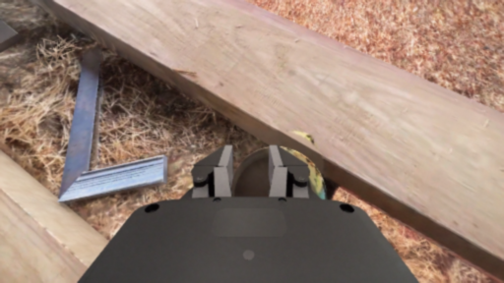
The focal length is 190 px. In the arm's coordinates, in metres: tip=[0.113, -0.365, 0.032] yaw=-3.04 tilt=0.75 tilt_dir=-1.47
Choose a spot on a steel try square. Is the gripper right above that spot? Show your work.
Steel try square: pixel (86, 188)
Going straight down, the gripper lands at: (251, 175)
Offset right in the picture: about -0.231 m
Offset up in the picture: about -0.005 m
Picture right, in the arm's axes = (cos(yaw), sin(yaw)) = (cos(-3.04), sin(-3.04)) = (-0.995, -0.101)
Picture up, in the arm's axes = (-sin(yaw), cos(yaw)) = (0.101, -0.995)
Move = offset right * picture right + offset up * picture up = -0.231 * (-0.995, -0.101) + (-0.005) * (0.101, -0.995) = (0.229, 0.028) m
Goal = tip + move = (0.113, -0.365) + (0.229, 0.028) = (0.342, -0.337) m
Length of the move = sqrt(0.229^2 + 0.028^2) = 0.231 m
Lined up (within 0.02 m)? 0.231 >= 0.02, so no
